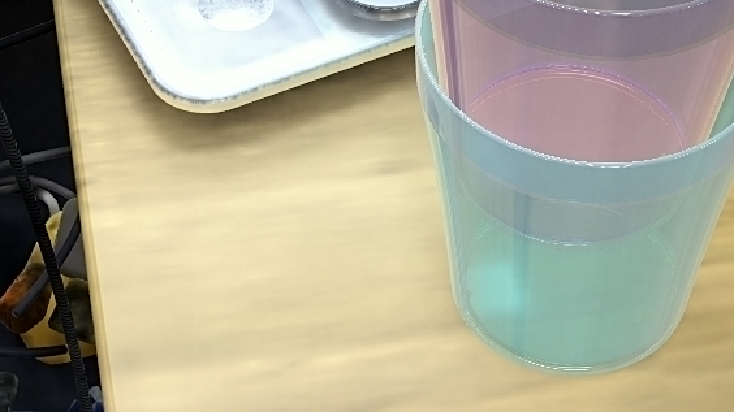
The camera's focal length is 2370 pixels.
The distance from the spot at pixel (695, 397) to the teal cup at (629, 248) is 6 centimetres.
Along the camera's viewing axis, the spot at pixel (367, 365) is 54 centimetres out.
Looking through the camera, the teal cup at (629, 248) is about 50 centimetres away.
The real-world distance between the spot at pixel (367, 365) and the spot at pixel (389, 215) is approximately 5 centimetres.
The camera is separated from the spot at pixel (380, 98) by 60 centimetres.
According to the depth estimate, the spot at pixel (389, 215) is 57 centimetres from the camera.
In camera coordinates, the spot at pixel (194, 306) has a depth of 55 centimetres.
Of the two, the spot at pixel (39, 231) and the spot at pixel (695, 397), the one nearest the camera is the spot at pixel (695, 397).
